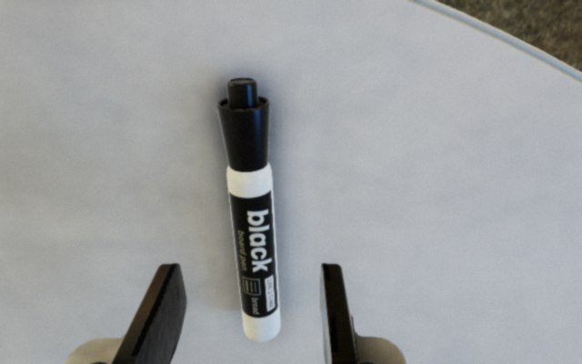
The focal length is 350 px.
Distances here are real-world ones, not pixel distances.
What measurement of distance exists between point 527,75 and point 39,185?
19.6 centimetres

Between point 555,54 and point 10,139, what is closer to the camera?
point 10,139

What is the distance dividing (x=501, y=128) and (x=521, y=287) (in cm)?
8.9

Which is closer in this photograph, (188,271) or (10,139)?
(10,139)

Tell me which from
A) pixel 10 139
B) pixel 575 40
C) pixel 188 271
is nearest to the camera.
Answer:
pixel 10 139

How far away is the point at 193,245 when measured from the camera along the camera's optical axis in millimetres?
161

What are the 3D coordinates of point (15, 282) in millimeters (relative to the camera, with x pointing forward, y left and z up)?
(174, 138, -50)

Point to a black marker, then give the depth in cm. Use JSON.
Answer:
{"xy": [244, 207], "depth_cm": 13.0}

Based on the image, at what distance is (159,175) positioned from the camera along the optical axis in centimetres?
14.4

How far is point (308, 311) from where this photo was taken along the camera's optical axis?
182 mm

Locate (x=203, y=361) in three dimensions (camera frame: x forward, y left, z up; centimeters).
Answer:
(20.3, 5.1, -10.5)

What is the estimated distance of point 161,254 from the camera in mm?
164

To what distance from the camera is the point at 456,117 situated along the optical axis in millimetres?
131

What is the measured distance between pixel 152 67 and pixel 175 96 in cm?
1.2

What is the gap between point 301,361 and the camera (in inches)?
7.96

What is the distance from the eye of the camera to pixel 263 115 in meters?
0.115

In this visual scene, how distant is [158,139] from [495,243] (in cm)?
15.4

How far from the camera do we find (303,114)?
0.131 meters
